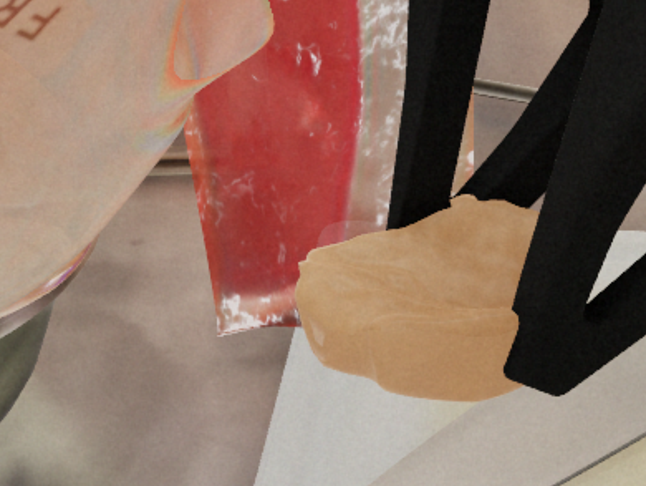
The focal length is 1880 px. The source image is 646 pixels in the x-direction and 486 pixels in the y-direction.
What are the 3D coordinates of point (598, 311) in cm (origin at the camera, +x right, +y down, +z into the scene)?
(4.6, 1.1, 31.1)

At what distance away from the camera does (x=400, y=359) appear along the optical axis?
0.997 feet

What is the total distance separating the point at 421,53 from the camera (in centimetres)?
32.3

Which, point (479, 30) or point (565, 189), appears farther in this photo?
point (479, 30)

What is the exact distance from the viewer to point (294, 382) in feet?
1.91

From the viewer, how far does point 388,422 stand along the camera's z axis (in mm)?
562

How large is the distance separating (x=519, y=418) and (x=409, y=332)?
0.856 ft

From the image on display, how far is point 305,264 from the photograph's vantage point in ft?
1.05

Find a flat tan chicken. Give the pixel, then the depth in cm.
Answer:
[418, 292], 31.7 cm

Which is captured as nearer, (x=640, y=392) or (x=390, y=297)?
(x=390, y=297)

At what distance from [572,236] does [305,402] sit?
28.6 centimetres

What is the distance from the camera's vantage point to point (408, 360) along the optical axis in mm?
304

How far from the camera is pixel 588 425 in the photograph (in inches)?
21.67

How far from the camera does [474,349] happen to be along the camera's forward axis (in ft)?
1.00

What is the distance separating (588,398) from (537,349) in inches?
10.27

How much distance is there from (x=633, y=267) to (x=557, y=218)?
2.5 centimetres

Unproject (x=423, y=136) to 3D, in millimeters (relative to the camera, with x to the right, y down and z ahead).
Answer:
(17, -18, 326)

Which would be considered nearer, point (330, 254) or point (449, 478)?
point (330, 254)
